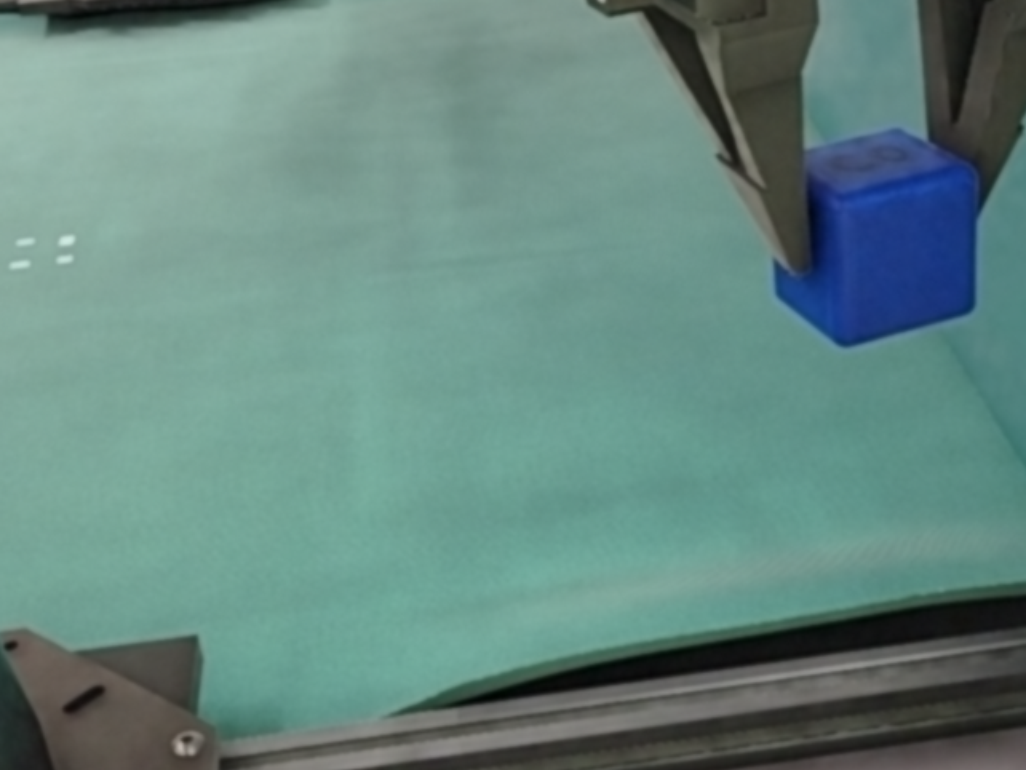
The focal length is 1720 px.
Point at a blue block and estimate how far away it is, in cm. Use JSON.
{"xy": [900, 238], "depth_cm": 41.5}
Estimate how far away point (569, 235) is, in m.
0.798
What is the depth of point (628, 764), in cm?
46.7
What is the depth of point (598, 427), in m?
0.640
